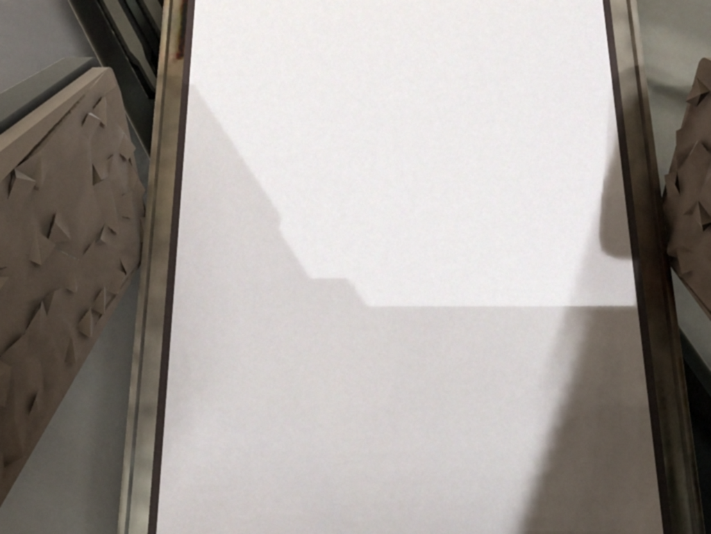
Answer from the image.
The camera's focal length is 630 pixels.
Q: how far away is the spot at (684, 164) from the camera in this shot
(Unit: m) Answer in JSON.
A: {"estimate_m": 0.08}
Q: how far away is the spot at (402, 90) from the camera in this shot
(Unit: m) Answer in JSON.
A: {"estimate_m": 0.09}
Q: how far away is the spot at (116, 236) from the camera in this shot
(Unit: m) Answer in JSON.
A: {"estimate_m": 0.07}
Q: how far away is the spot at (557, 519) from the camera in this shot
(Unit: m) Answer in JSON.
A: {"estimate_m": 0.07}
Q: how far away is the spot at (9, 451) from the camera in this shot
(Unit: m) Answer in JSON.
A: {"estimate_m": 0.05}
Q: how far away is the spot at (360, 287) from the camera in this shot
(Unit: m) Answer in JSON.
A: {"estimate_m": 0.08}
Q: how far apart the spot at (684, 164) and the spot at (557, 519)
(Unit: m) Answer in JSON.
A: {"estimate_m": 0.04}
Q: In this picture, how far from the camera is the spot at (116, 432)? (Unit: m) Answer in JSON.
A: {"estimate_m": 0.11}
